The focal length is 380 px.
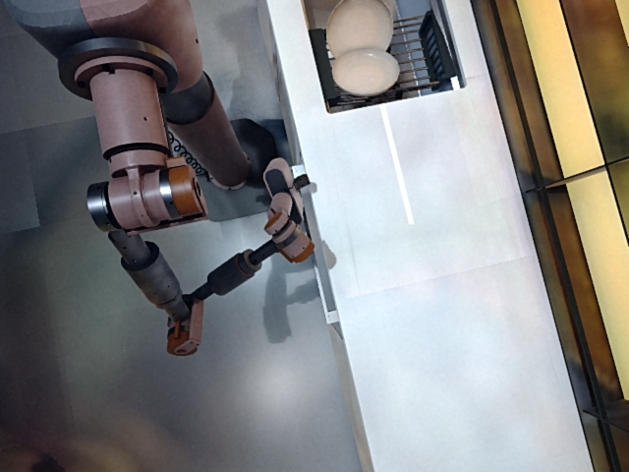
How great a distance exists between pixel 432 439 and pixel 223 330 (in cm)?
110.1

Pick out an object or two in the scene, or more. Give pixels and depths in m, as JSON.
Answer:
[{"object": "dish rack", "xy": [326, 72], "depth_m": 1.049}, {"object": "beige plate", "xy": [374, 77], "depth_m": 1.093}]

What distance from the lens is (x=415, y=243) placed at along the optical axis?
3.286 feet

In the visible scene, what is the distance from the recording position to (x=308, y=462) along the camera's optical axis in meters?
1.752

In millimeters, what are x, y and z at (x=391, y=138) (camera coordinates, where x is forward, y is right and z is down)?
(1023, 209, -265)

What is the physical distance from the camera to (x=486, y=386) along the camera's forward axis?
3.215 ft

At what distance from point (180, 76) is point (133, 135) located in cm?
23.4

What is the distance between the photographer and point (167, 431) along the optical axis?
173.0 cm

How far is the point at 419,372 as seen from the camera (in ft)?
3.193

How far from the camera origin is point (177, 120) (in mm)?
1030

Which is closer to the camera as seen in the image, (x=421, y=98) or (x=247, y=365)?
(x=421, y=98)

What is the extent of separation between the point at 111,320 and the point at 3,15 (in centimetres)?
158.6

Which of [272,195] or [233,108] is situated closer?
[272,195]

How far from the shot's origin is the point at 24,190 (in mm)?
1786

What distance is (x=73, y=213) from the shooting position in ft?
5.869

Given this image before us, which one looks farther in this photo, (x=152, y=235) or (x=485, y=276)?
(x=152, y=235)

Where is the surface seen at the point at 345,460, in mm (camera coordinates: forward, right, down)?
(1762, 144, 1048)

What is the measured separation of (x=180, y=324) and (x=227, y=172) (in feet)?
2.912
